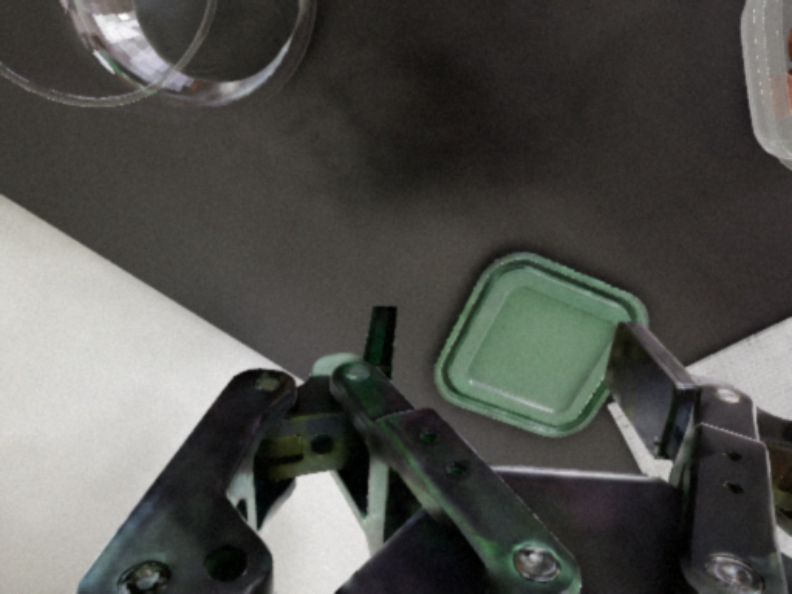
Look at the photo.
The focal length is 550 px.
- Given the gripper's current pointing direction, how far ahead of the fingertips is the green lid? Tell me briefly.
- Around 3.8 inches forward.
- To center the gripper on the green lid, go left or right? Tell me briefly.
- Right, that's it.
- How far do I need to slide sideways to line up with the surface at (358, 102)? Tell me briefly.
- Should be 2.0 inches left.
- In tool terms, how much left/right and up/down until the tool tip points at the surface at (132, 141)? Tell me briefly.
- Just 6.0 inches left and 1.8 inches up.
